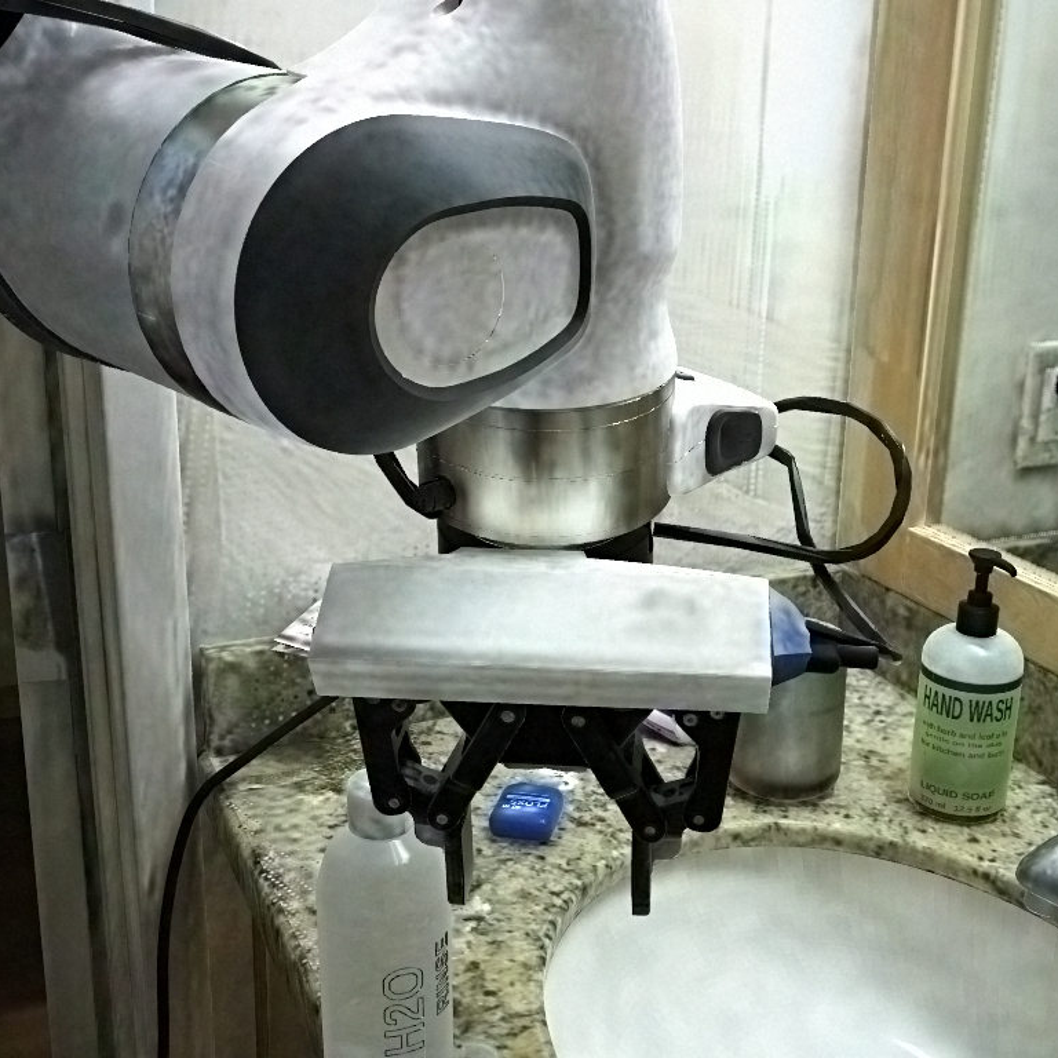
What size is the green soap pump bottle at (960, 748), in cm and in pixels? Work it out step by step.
Real span ≈ 12.8 cm
Endpoints: (952, 820), (975, 638)
Span in the image = √((975 - 952)² + (820 - 638)²) = 183 px
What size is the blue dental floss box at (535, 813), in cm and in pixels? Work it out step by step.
Real span ≈ 4.4 cm
Endpoints: (494, 808), (560, 816)
Span in the image = √((560 - 494)² + (816 - 808)²) = 66 px
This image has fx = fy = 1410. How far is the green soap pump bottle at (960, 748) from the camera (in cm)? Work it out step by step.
Depth = focal length × real span / span in the image = 1410 × 12.8 / 183 = 98.6 cm
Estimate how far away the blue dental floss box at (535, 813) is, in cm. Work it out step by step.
Depth = focal length × real span / span in the image = 1410 × 4.4 / 66 = 94.0 cm
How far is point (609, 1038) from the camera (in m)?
0.854
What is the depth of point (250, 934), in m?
1.092
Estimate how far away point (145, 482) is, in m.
0.946
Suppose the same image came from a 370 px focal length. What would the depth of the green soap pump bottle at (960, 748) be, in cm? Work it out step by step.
Depth = focal length × real span / span in the image = 370 × 12.8 / 183 = 25.9 cm
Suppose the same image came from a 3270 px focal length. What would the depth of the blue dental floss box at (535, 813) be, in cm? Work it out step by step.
Depth = focal length × real span / span in the image = 3270 × 4.4 / 66 = 218.0 cm
